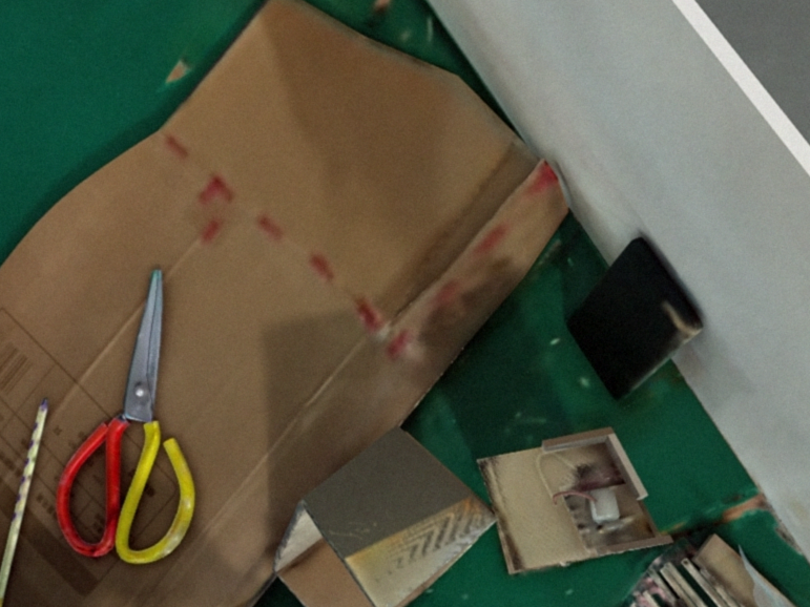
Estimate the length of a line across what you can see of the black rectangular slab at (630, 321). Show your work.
Actual size: about 8.1 cm
Opposite edges: (596, 283), (666, 361)
Size in pixels = sqrt((666 - 596)^2 + (361 - 283)^2) = 105 px
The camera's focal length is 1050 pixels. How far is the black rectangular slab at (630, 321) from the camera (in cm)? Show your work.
Depth = focal length * actual size / size in pixels = 1050 * 8.1 / 105 = 81.0 cm
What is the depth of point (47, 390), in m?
0.894
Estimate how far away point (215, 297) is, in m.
0.879
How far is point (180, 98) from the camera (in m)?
1.003
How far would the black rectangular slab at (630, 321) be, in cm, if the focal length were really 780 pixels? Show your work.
Depth = focal length * actual size / size in pixels = 780 * 8.1 / 105 = 60.2 cm
